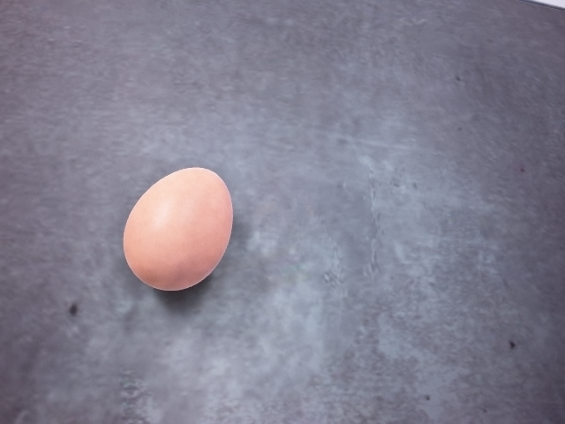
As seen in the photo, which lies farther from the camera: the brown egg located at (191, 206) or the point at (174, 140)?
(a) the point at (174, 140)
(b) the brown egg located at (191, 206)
(a)
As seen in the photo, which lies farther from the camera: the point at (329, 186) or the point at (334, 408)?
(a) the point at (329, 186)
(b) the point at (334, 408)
(a)
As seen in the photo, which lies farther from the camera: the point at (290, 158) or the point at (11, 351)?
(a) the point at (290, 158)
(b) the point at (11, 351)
(a)
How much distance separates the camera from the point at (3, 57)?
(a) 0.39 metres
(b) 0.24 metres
(b)
